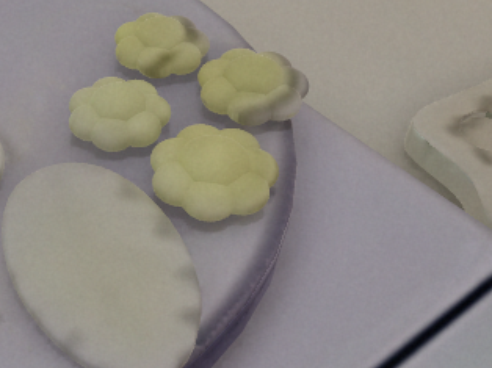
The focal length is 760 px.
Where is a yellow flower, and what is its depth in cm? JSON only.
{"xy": [232, 184], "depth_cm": 12.4}
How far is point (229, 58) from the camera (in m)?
0.147
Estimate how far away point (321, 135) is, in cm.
15.8
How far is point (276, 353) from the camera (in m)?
0.123
